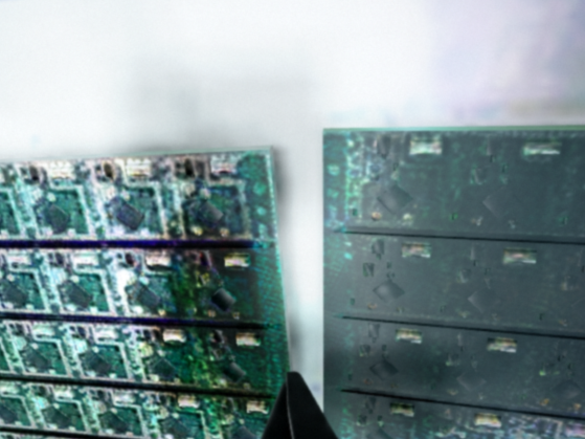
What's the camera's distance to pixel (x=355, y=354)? ~11 centimeters
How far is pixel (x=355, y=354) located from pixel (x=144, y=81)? ~8 centimeters
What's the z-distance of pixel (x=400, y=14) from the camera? ~8 centimeters
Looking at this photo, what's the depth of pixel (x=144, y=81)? ~9 centimeters
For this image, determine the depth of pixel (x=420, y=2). ~8 centimeters
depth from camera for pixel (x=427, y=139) ~9 centimeters
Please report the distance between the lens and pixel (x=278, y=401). ~9 centimeters
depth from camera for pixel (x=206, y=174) ~10 centimeters
